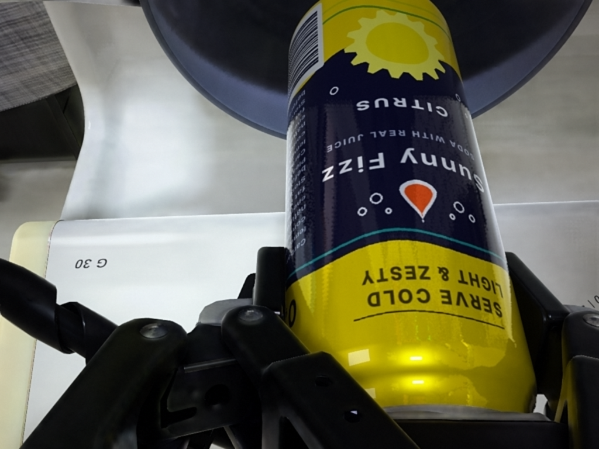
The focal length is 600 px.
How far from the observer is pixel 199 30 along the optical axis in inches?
10.29

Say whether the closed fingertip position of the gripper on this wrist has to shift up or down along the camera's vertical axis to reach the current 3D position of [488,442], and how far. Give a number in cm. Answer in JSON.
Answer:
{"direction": "down", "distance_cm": 1.9}

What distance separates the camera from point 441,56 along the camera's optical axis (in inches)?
6.86

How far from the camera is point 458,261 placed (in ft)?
0.41

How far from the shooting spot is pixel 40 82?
0.60 metres

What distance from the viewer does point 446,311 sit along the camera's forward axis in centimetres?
11.8

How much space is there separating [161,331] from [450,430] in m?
0.05

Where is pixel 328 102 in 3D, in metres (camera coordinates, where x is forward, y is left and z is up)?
(0.162, -0.008, 0.033)

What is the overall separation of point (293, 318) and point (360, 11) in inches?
3.87

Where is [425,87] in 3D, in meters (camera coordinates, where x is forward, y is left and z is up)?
(0.160, -0.034, 0.037)

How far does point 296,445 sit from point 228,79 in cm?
19.8

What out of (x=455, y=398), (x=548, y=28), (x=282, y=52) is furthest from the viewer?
(x=282, y=52)

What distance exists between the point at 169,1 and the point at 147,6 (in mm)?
25

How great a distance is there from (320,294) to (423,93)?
2.54 inches

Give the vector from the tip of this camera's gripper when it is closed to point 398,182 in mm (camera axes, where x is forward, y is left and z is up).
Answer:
(-34, 1, 24)

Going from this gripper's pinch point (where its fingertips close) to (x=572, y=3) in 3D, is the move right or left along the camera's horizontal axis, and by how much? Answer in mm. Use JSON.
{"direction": "right", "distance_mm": 80}

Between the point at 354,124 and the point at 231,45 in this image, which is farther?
the point at 231,45

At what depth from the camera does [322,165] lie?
150 mm

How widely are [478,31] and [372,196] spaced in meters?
0.18

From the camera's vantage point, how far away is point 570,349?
0.11 m

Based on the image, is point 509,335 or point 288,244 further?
point 288,244

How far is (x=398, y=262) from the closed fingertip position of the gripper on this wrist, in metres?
0.05

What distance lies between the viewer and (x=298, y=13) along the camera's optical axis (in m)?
0.31

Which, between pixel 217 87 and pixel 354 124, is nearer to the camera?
pixel 354 124

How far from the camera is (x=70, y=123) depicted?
2.218 feet

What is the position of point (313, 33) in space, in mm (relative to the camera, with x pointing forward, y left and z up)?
(185, -4, 59)

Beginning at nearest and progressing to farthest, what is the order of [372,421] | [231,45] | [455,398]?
[372,421]
[455,398]
[231,45]
